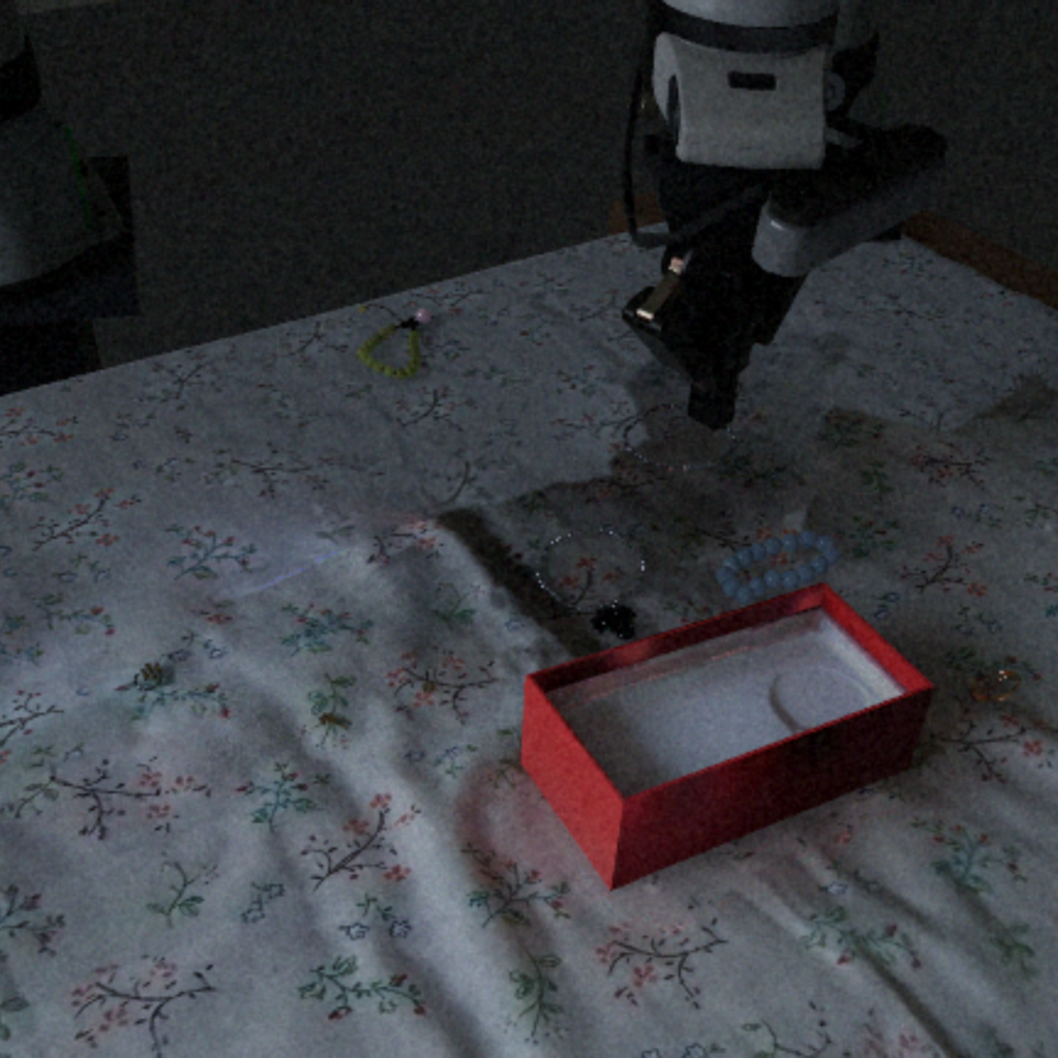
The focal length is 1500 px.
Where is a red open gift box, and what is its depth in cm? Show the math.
Position in the image: (819, 686)
Edge pixels: (543, 793), (895, 649)
Apparent size = sqrt((895 - 543)^2 + (793 - 649)^2) = 380 px
Real size ≈ 19.3 cm
Distance from the camera = focal length * real size / apparent size = 1500 * 19.3 / 380 = 76.2 cm
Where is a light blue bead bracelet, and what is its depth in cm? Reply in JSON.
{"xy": [787, 576], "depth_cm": 87.4}
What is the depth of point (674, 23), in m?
0.660
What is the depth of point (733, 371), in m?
0.807
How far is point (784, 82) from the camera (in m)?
0.653
